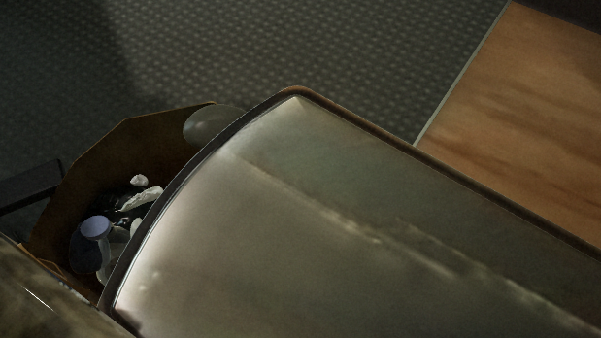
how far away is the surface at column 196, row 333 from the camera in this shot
0.35 m
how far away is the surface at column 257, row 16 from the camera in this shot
1.40 m
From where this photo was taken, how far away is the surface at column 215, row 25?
1.39 m
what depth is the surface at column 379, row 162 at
0.41 m
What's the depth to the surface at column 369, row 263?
0.37 m
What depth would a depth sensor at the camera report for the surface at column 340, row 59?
1.31 m
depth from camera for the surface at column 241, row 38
1.36 m
